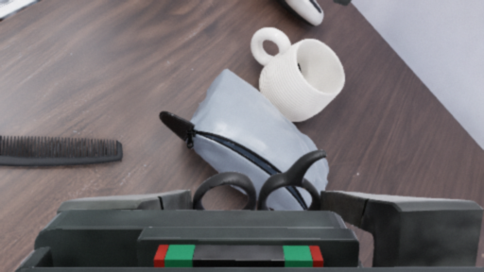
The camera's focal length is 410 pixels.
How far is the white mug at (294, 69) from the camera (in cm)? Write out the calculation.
True size ≈ 12.2 cm
Edge pixels: (257, 32), (328, 103)
Size in pixels = √((328 − 257)² + (103 − 32)²) = 100 px
Distance = focal length × true size ÷ size in pixels = 410 × 12.2 ÷ 100 = 50.0 cm
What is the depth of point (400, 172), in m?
0.610
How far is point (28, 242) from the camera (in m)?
0.339
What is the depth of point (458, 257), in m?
0.101
